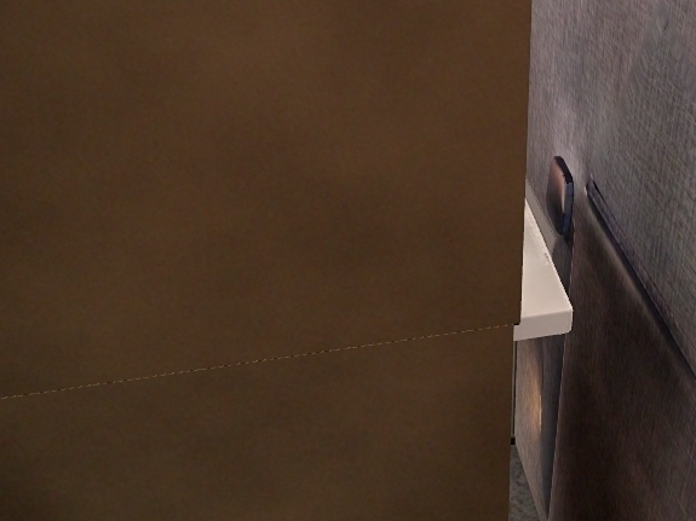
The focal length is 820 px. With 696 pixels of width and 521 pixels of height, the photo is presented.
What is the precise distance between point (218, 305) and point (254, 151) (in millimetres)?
97

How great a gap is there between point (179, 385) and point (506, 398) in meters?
0.199

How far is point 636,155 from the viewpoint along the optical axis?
22.20 inches

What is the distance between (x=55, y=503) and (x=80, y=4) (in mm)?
330

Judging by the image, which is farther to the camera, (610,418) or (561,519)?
(561,519)

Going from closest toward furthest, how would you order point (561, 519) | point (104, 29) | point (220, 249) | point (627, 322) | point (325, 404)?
1. point (104, 29)
2. point (220, 249)
3. point (325, 404)
4. point (627, 322)
5. point (561, 519)

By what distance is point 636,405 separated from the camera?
2.095 feet

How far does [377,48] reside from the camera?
1.185ft

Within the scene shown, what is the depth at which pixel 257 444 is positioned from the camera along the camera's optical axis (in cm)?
51.5

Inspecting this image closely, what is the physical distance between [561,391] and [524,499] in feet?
1.013

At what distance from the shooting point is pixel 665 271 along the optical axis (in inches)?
21.33

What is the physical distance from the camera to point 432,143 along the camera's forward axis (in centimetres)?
39.3

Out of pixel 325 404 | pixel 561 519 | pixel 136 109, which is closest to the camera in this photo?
pixel 136 109

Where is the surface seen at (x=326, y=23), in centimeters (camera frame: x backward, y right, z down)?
(-35.2, -0.9, -10.2)

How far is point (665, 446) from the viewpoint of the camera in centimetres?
58.8

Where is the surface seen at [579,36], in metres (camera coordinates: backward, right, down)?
(-0.649, 0.186, -0.180)

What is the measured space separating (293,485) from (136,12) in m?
0.324

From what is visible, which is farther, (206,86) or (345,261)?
(345,261)

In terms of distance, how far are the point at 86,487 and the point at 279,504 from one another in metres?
0.122

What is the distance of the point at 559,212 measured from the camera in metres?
0.746

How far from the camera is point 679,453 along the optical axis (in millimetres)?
562

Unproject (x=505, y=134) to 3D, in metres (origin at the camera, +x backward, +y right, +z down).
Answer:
(-0.394, 0.076, -0.061)

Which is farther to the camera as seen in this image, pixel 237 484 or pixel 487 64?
pixel 237 484
